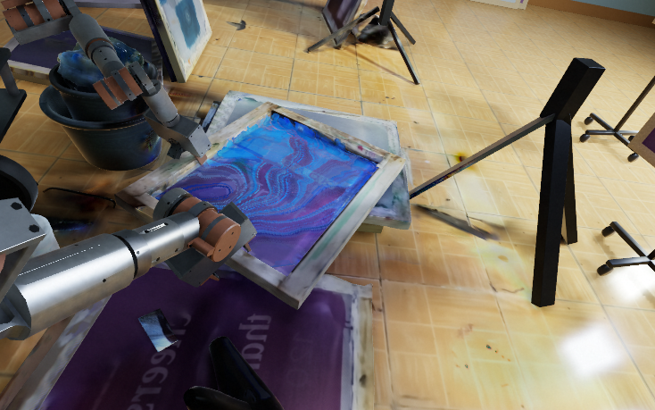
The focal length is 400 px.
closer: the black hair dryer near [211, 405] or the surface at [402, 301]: the black hair dryer near [211, 405]
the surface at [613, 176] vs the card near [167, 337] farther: the surface at [613, 176]
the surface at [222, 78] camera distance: 165.0 cm
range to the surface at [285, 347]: 80.4 cm
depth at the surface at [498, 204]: 134.4 cm
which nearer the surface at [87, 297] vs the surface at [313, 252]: the surface at [87, 297]
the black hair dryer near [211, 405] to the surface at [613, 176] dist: 171.7 cm
